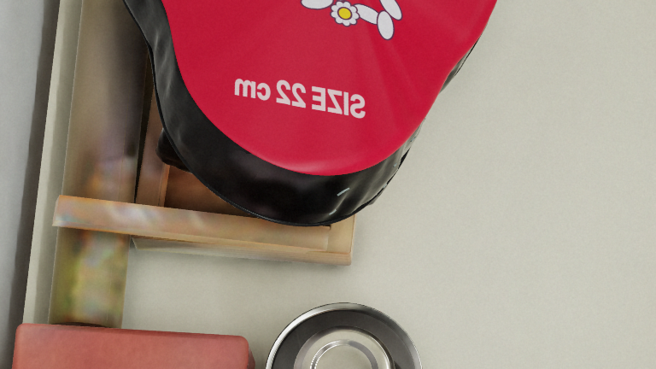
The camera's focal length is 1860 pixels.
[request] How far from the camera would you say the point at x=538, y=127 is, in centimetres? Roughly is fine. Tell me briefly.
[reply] Maybe 99 centimeters.
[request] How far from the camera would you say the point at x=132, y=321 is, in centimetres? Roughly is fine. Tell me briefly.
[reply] Maybe 96 centimeters.
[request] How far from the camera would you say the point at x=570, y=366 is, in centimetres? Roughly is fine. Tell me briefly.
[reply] Maybe 95 centimeters.
